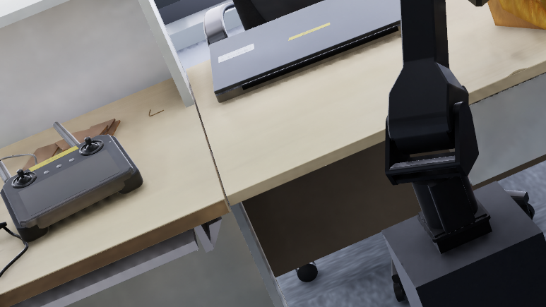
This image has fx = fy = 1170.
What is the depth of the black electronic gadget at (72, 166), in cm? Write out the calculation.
True size: about 18.4 cm
Endpoints: (4, 201), (120, 143)
Apparent size = sqrt((120 - 4)^2 + (201 - 143)^2) = 130 px
Depth = focal length * true size / apparent size = 1170 * 18.4 / 130 = 165.6 cm
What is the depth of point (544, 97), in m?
1.608
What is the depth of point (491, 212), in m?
1.245
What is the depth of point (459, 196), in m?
1.183
